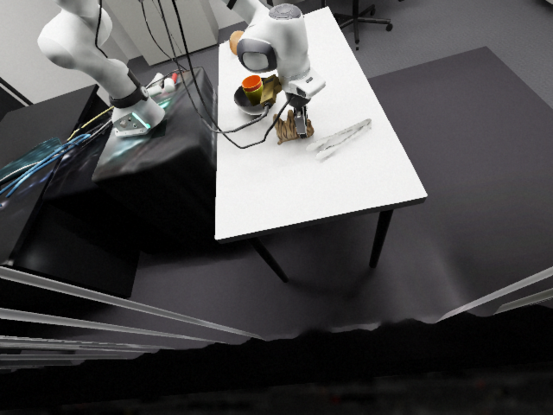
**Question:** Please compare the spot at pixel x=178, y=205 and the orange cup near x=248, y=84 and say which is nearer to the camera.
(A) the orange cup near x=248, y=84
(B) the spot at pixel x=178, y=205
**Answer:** A

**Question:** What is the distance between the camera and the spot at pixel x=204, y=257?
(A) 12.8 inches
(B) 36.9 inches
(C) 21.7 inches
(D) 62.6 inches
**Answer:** D

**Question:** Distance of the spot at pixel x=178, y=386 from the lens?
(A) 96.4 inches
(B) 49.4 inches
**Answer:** B

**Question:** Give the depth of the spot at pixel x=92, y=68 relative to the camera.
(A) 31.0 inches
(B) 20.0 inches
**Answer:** A

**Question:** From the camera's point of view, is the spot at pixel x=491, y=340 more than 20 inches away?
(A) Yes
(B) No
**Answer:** A

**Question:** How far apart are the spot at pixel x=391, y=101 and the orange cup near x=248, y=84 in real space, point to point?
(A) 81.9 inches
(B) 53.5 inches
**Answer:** B

